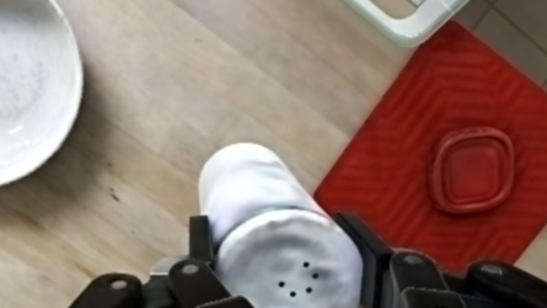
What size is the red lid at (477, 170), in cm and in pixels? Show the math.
Real size ≈ 6.8 cm
Opposite edges: (426, 170), (513, 170)
Apparent size = 513 - 426 = 87 px
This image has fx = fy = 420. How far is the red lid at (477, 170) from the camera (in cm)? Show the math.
Distance from the camera = focal length · real size / apparent size = 420 · 6.8 / 87 = 32.8 cm
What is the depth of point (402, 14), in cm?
32.4
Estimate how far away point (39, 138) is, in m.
0.296
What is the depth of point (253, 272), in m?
0.135
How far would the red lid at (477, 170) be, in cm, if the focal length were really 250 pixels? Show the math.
Distance from the camera = focal length · real size / apparent size = 250 · 6.8 / 87 = 19.5 cm
